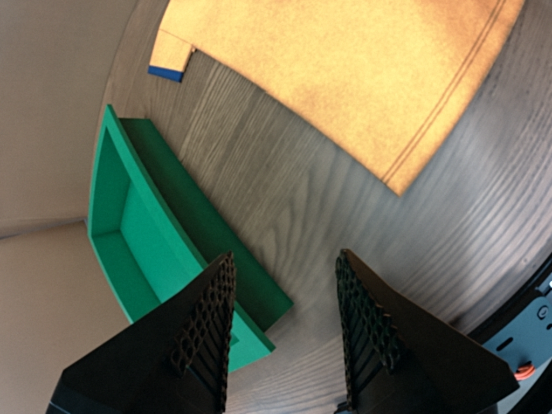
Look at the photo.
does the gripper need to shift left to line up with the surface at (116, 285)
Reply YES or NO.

YES

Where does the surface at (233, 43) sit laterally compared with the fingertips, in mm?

52 millimeters to the left

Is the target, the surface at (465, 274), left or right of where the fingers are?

right

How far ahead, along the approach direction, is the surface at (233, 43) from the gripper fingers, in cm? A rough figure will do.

about 20 centimeters

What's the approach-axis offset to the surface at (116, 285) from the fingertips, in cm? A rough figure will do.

about 16 centimeters

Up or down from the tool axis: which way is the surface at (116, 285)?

down

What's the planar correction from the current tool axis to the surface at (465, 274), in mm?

143 millimeters to the right, then 47 millimeters down

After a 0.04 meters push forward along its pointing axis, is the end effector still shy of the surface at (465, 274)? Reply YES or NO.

NO

